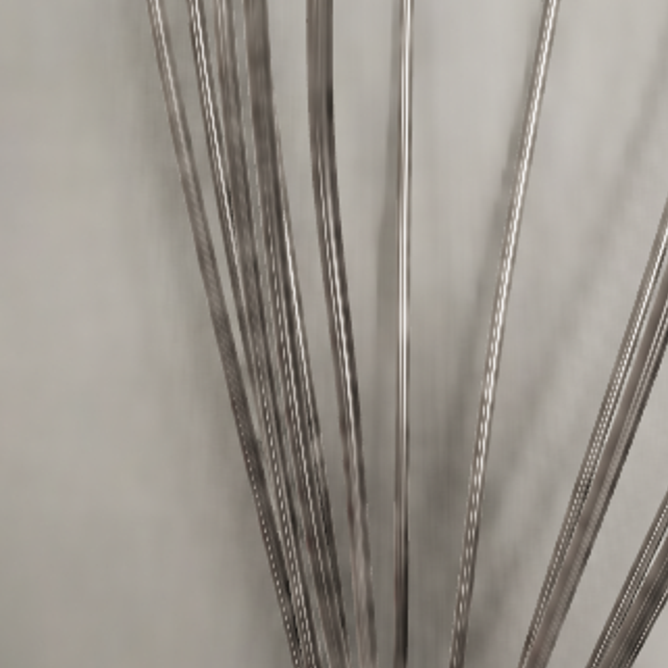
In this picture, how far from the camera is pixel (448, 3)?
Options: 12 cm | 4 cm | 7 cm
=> 12 cm
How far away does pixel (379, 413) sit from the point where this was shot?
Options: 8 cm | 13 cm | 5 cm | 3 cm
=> 13 cm
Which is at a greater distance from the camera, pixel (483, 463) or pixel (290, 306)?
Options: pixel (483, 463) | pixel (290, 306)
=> pixel (483, 463)
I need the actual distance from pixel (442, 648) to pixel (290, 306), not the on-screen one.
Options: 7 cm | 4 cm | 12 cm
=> 7 cm
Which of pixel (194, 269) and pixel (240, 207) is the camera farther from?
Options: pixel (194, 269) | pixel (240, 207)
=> pixel (194, 269)
